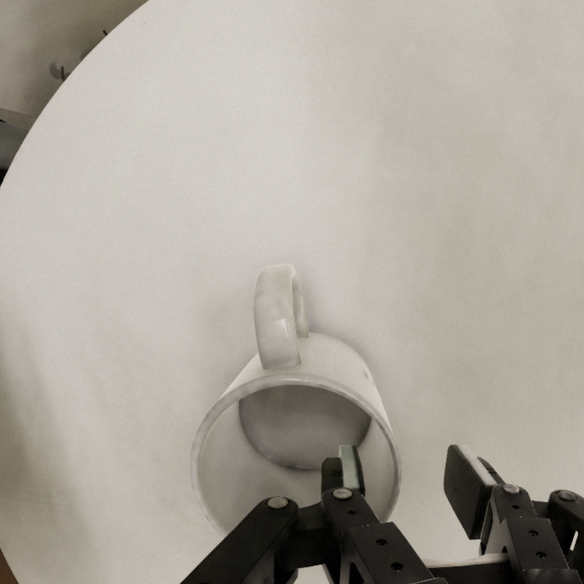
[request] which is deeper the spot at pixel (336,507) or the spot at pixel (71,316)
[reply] spot at pixel (71,316)
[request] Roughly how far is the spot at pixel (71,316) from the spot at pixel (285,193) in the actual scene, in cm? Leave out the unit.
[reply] 15.1
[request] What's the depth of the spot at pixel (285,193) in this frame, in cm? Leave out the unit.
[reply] 23.7
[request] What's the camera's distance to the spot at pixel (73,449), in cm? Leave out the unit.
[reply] 25.1
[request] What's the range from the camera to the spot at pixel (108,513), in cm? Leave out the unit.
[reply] 25.2
